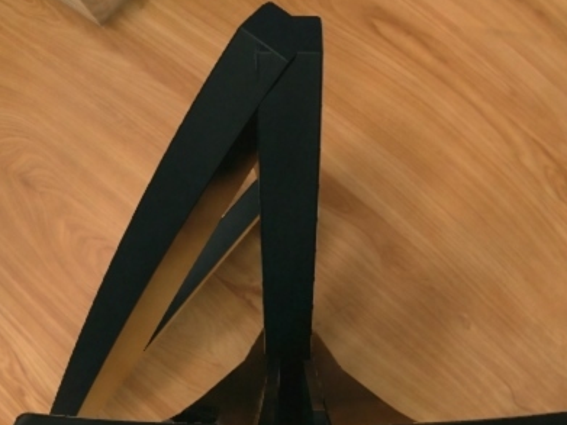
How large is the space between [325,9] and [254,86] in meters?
0.176

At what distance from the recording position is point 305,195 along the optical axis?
0.289ft

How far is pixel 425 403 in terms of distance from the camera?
0.208 metres

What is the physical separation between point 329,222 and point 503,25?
0.159 m

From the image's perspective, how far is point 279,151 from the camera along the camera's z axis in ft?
0.274

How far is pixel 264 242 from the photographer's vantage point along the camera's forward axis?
93 millimetres

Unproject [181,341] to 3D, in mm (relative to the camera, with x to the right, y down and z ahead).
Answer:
(-51, 63, 211)

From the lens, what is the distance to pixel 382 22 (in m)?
0.227

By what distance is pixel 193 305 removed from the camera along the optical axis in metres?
0.213

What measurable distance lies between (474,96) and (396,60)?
0.152ft

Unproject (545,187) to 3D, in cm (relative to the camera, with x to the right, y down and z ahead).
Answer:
(14.4, -1.8, 21.8)

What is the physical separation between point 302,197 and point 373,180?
13.7 centimetres

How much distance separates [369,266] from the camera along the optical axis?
8.44 inches

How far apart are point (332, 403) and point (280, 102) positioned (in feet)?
0.189

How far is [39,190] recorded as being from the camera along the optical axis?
219 mm

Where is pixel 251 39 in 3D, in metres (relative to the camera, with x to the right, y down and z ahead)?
(-0.005, -0.031, 0.075)

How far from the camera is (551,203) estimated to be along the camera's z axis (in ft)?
0.714

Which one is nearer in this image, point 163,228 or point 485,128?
point 163,228

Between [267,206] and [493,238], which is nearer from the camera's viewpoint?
[267,206]

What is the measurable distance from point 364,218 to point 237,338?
86 mm

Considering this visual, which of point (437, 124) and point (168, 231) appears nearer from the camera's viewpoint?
point (168, 231)
